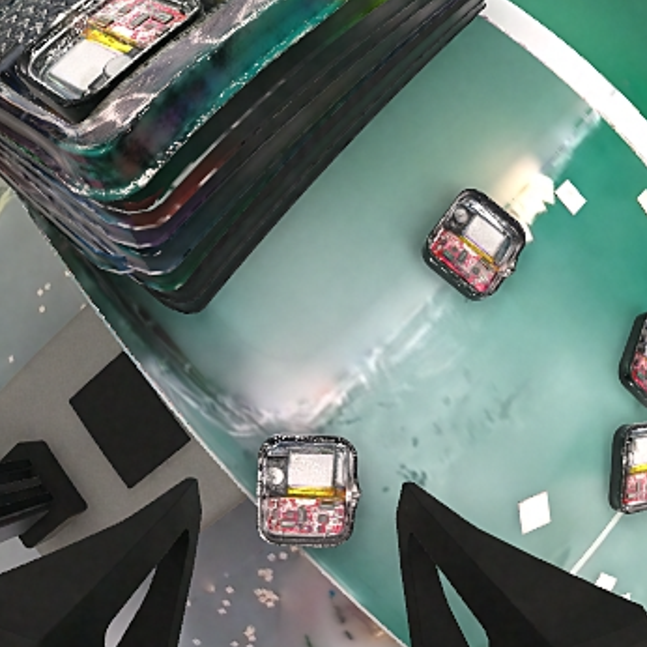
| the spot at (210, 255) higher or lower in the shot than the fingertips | higher |
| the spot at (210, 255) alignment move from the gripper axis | 3.5 cm to the left, then 5.6 cm up |
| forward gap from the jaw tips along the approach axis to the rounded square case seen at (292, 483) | 3.9 cm |
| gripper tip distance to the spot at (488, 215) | 14.9 cm |
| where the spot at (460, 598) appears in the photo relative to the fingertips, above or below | below |
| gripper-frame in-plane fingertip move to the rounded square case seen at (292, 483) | 0.2 cm to the left, then 2.7 cm down |
